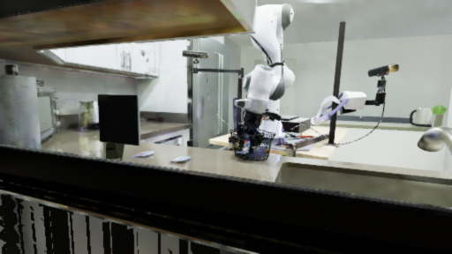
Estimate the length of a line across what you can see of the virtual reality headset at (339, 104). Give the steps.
Physical size ≈ 29.5 cm
Opposite edges: (317, 113), (366, 95)
Apparent size = √((366 − 317)² + (113 − 95)²) = 52 px
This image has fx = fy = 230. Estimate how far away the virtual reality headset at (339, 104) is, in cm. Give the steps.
Distance from the camera = focal length × physical size / apparent size = 230 × 29.5 / 52 = 130.5 cm
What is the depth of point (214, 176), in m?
0.410
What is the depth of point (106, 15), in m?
0.582
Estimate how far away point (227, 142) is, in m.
1.361
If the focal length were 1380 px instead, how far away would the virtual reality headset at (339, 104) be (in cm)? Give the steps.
Distance from the camera = focal length × physical size / apparent size = 1380 × 29.5 / 52 = 782.9 cm
